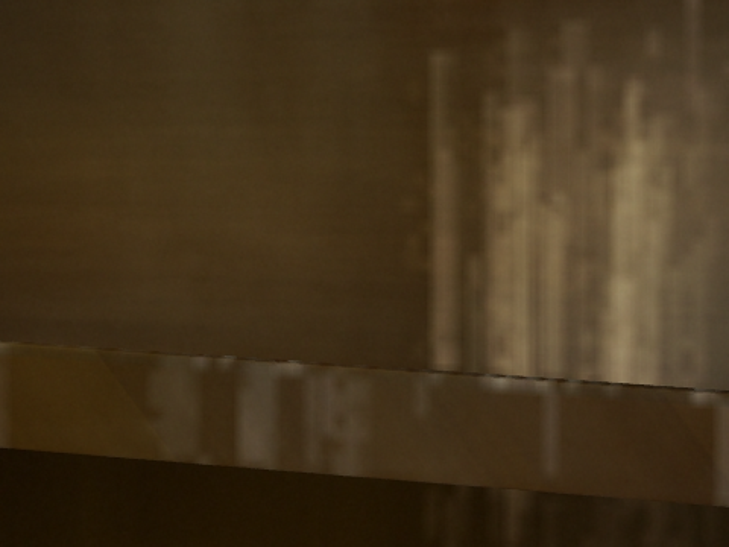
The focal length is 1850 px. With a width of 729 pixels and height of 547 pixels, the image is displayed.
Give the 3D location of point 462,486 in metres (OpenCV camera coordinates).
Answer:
(0.022, 0.049, 0.423)

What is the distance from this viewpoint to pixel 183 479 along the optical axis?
17.21 inches

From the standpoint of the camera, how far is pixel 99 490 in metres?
0.442

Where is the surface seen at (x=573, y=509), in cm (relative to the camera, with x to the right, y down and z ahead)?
(4.7, 5.3, 41.9)

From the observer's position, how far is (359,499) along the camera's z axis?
0.429 metres

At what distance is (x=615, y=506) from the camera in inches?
16.42

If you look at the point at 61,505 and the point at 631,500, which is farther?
the point at 61,505

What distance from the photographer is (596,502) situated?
41.8 cm

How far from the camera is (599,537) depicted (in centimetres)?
42.0

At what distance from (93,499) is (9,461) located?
2.2 cm

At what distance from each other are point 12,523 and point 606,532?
0.470 ft

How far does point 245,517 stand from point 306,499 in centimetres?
1.6

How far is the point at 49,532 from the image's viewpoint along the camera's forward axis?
44.8 cm

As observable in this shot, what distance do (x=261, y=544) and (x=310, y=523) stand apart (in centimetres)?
1.3

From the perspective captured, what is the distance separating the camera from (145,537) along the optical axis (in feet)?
1.453

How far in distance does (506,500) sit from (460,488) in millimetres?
11

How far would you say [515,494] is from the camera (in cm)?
42.1

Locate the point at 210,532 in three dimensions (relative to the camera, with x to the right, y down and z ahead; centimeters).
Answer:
(-3.7, 6.1, 43.9)
